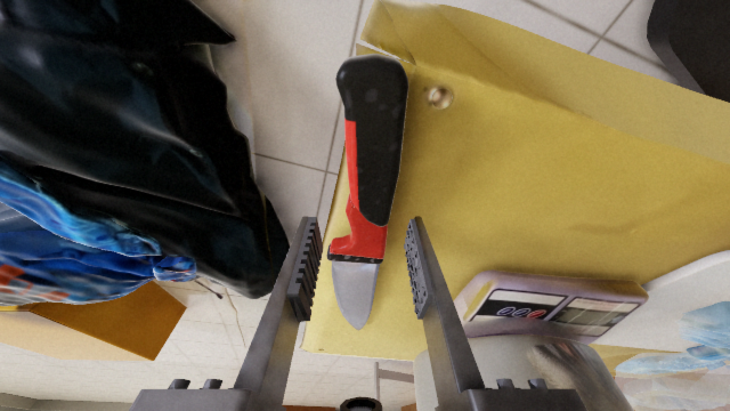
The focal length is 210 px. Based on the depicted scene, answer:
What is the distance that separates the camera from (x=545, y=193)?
12.9 centimetres

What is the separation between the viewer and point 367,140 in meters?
0.09

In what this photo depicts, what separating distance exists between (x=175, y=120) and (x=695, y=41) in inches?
22.92

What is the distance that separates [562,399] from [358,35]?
0.35 metres

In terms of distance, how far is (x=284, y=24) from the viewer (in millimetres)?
264

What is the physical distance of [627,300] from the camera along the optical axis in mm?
184

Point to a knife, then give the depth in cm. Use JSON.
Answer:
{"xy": [378, 162], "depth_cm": 9.6}

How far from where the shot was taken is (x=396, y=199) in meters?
0.13

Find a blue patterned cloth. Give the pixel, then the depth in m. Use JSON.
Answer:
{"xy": [54, 242], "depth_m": 0.335}

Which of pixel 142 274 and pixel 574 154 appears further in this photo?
pixel 142 274

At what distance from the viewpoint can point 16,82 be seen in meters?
0.19

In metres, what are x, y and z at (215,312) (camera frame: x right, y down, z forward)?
(-0.600, 0.426, 0.848)

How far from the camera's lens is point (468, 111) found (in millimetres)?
98

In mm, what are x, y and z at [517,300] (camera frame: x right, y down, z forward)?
(132, 82, 184)

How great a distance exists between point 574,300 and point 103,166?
0.52 meters

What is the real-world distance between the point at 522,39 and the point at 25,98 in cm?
40.9

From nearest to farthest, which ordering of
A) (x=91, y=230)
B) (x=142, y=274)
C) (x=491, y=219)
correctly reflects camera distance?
(x=491, y=219), (x=91, y=230), (x=142, y=274)

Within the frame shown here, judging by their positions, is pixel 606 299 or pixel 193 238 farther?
pixel 193 238

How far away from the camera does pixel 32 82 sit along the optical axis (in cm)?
19.0
